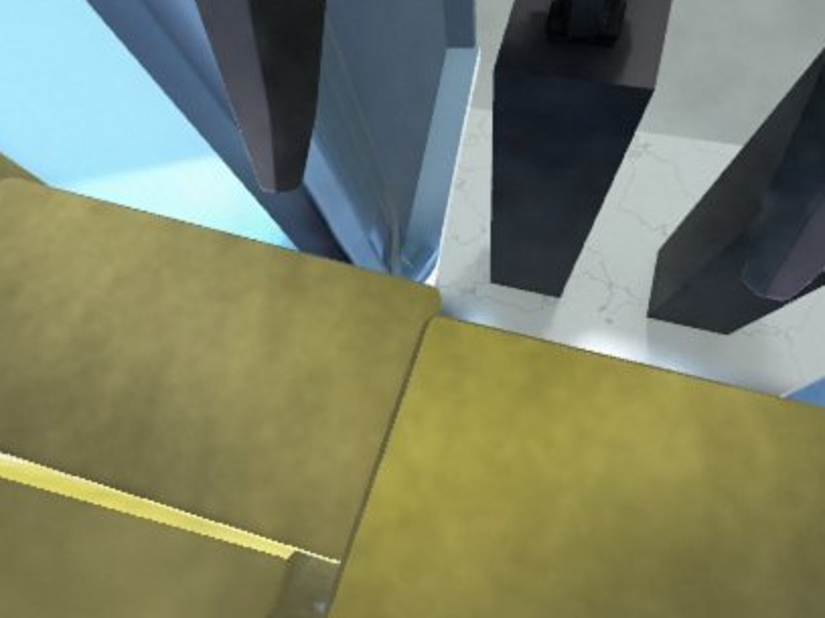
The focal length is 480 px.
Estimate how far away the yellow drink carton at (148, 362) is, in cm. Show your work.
Actual span ≈ 2.7 cm
Edges: (107, 489), (194, 223)
Apparent span = √((194 − 107)² + (489 − 223)²) = 280 px
Distance from the camera = focal length × actual span / apparent span = 480 × 2.7 / 280 = 4.6 cm
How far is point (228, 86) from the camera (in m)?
0.086
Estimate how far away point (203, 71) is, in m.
0.163
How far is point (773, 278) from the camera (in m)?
0.075
